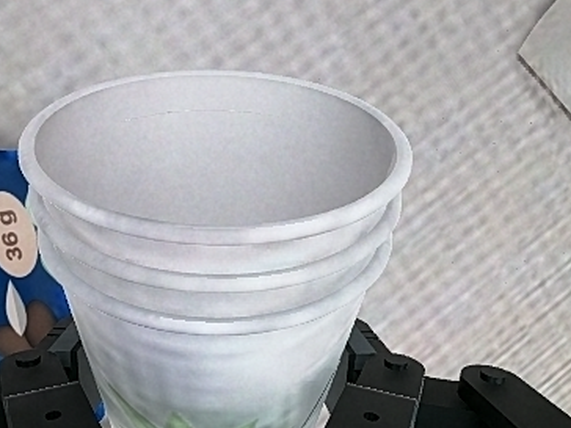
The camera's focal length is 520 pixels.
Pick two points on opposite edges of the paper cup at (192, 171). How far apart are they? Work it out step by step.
Actual span ≈ 5.9 cm
Edges: (22, 171), (410, 171)
Apparent span = 410 − 22 = 388 px
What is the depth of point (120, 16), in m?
0.22
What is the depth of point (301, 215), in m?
0.13
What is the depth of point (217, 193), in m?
0.14
